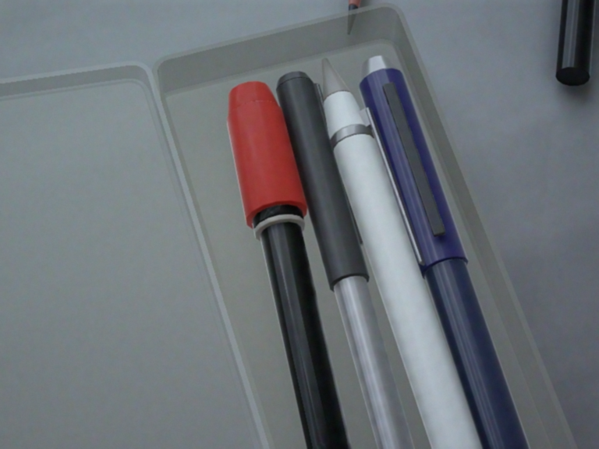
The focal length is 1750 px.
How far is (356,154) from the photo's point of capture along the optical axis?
44.5 cm

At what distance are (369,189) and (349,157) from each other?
11 millimetres

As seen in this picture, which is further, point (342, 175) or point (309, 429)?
point (342, 175)

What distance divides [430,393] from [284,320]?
0.039 meters

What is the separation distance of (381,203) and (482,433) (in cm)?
6.4

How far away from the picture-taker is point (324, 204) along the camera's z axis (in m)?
0.439

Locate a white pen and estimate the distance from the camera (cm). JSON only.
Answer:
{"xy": [345, 138], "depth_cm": 44.7}

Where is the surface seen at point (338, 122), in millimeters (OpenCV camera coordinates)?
(10, -26, 450)

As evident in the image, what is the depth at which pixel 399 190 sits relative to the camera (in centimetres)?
44.1

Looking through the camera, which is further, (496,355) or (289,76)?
(289,76)

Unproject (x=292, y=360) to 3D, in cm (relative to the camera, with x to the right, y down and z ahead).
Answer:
(-0.2, 3.2, 41.8)

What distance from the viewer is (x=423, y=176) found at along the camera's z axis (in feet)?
1.436

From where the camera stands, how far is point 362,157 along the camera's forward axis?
44.4cm

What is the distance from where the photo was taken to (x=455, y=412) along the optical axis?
1.351ft

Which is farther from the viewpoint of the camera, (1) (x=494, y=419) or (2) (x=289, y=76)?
(2) (x=289, y=76)

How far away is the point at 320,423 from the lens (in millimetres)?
409

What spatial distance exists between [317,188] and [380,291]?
31 mm

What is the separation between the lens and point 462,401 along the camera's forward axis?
1.361 ft
